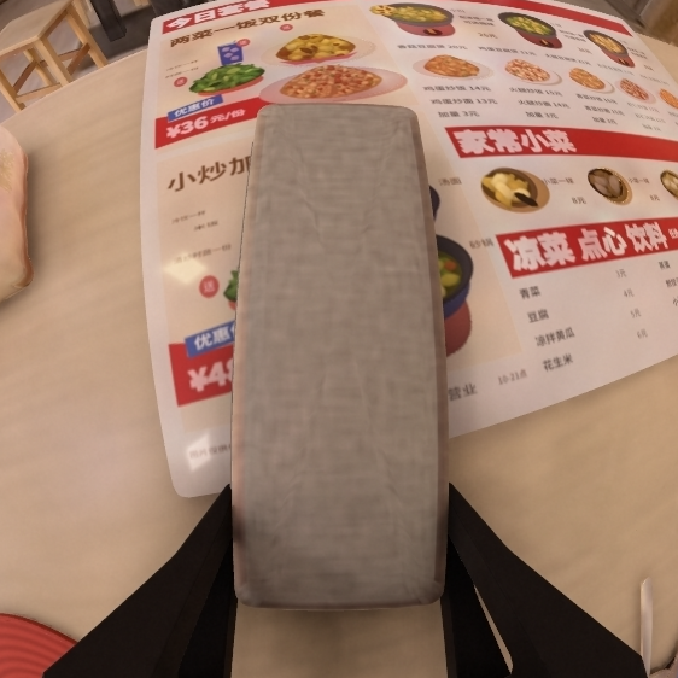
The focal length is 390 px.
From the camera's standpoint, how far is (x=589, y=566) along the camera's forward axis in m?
0.12

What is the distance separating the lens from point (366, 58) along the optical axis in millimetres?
172

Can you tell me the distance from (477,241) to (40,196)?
21.1 centimetres

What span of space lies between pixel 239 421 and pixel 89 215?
5.05 inches

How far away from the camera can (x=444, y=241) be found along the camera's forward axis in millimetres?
146

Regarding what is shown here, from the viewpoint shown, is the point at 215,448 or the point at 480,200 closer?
the point at 215,448

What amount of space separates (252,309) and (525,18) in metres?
0.30

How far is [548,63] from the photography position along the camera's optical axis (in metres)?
0.18

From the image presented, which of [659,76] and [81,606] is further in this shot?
[659,76]

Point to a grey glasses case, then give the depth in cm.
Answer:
(320, 256), 10.7 cm

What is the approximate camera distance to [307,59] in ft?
0.56

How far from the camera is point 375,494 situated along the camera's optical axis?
93 mm

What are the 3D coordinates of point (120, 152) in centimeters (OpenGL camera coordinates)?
(-10.6, 9.3, -15.5)

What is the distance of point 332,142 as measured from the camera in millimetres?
117

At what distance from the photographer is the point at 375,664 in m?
0.11

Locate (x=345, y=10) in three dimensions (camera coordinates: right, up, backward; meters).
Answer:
(0.007, 0.209, -0.185)

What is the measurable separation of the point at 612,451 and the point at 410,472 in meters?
0.10

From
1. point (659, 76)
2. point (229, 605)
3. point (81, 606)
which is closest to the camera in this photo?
point (229, 605)
